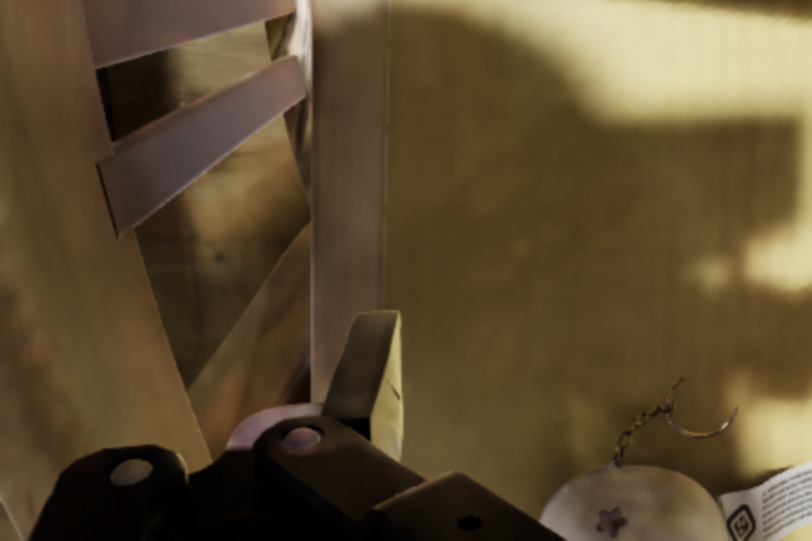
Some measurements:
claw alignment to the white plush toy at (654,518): Right: 0.027 m and down: 0.118 m.
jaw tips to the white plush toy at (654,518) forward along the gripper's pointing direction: 0.110 m.
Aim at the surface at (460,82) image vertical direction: Up.
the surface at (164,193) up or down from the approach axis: Down.
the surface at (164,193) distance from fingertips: 0.182 m.
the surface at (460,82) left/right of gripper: Left.
